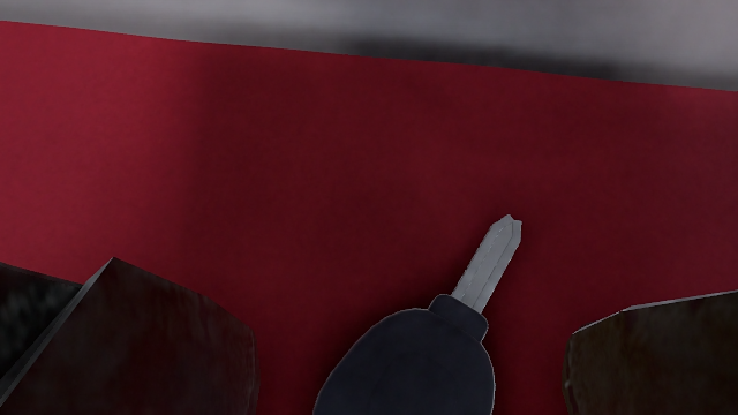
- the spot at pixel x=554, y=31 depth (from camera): 5 inches
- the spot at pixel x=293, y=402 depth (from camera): 5 inches
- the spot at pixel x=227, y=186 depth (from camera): 5 inches
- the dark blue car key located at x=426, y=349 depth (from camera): 4 inches
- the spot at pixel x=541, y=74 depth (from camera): 5 inches
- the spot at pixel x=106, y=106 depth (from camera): 5 inches
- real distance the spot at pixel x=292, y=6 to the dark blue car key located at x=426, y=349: 3 inches
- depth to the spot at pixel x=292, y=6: 5 inches
